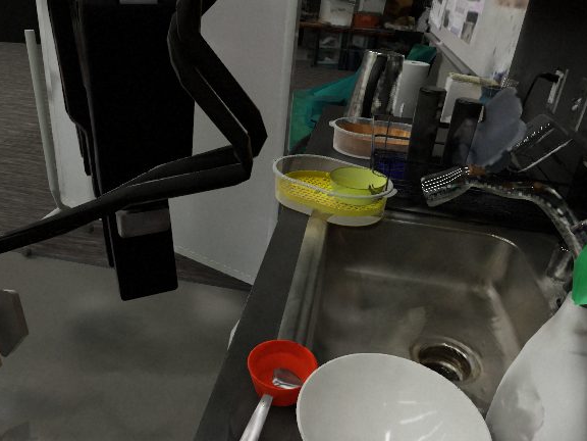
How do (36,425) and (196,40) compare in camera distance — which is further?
(36,425)

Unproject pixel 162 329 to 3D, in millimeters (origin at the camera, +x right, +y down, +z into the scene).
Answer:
(-516, 427, 1950)

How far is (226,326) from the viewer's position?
200.7cm

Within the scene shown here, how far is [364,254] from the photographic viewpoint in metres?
1.057

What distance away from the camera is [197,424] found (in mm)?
1568

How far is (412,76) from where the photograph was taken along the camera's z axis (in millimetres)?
1675

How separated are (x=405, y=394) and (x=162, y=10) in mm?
499

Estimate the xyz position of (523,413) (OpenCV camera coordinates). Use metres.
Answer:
(0.193, 0.163, 0.431)

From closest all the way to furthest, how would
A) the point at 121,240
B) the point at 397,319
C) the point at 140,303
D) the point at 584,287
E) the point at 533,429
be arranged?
1. the point at 121,240
2. the point at 584,287
3. the point at 533,429
4. the point at 397,319
5. the point at 140,303

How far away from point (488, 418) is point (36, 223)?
19.13 inches

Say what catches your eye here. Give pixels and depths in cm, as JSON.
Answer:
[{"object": "red cup", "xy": [266, 360], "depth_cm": 59.9}, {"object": "translucent tub", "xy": [329, 207], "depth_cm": 96.5}, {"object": "kettle", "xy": [382, 84], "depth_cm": 150.1}]

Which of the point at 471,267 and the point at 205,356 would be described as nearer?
the point at 471,267

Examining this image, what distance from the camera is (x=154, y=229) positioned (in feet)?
0.552

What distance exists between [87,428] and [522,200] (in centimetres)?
138.0

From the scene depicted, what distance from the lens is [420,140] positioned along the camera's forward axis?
1.058m

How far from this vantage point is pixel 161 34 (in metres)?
0.122

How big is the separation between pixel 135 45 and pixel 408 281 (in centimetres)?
98.5

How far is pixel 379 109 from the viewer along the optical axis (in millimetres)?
1533
